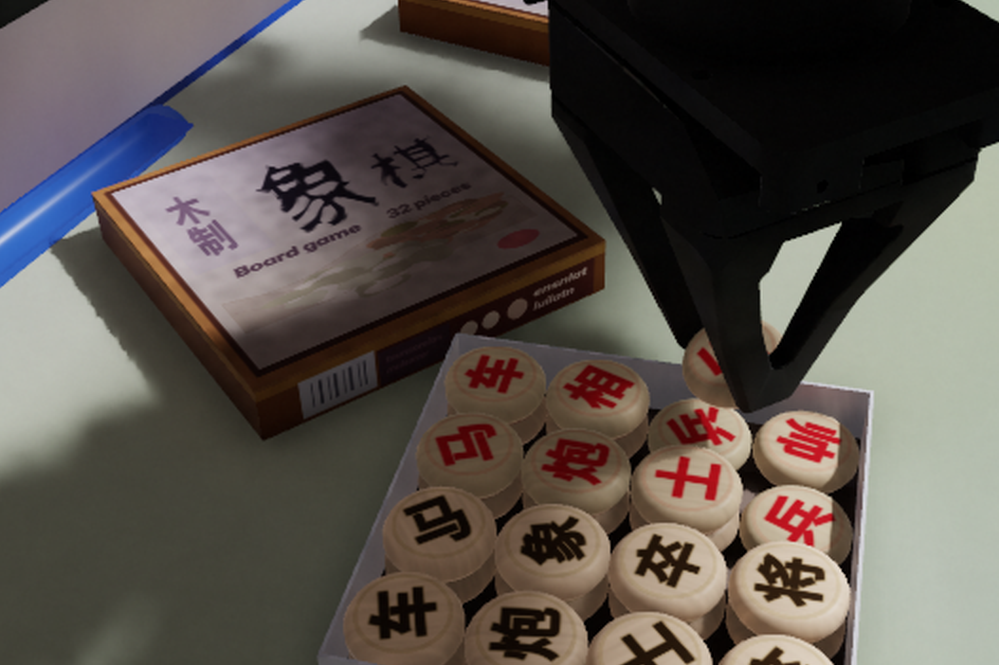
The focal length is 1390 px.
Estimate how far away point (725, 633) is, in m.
0.318
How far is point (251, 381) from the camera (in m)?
0.363
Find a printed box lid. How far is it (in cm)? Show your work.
Location: (402, 232)
Endpoints: (167, 321), (511, 168)
Size in the image = √((511 − 167)² + (321 − 168)²) = 376 px
Physical size ≈ 11.7 cm
Depth = focal length × physical size ÷ size in the image = 1390 × 11.7 ÷ 376 = 43.3 cm
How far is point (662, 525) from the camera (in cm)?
32.2
